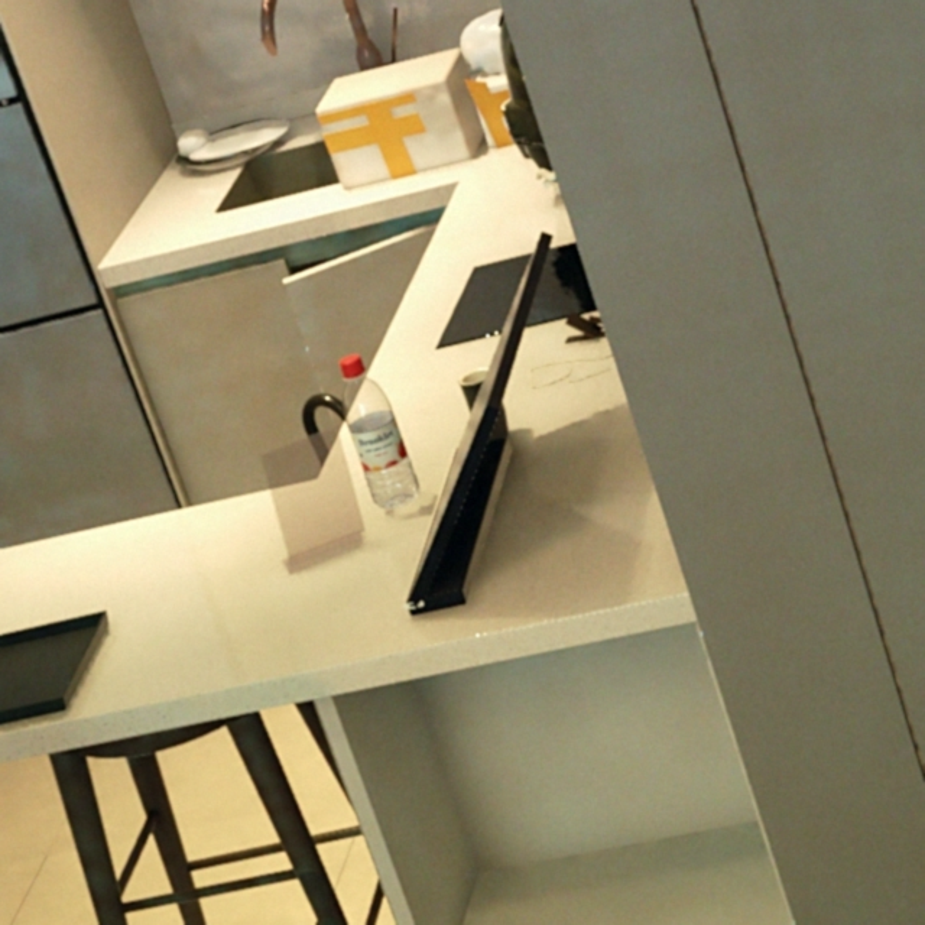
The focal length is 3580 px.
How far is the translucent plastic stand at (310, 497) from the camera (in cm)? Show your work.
Actual size ≈ 15.9 cm
Edges: (295, 440), (328, 560)
Size in pixels = √((328 − 295)² + (560 − 440)²) = 124 px
Distance from the camera = focal length × actual size ÷ size in pixels = 3580 × 15.9 ÷ 124 = 459.0 cm
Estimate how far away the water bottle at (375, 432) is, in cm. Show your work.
Actual size ≈ 18.1 cm
Edges: (356, 377), (401, 507)
Size in pixels = √((401 − 356)² + (507 − 377)²) = 138 px
Distance from the camera = focal length × actual size ÷ size in pixels = 3580 × 18.1 ÷ 138 = 469.6 cm
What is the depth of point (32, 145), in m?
5.976
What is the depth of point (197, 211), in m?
6.137
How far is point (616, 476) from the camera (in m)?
4.506
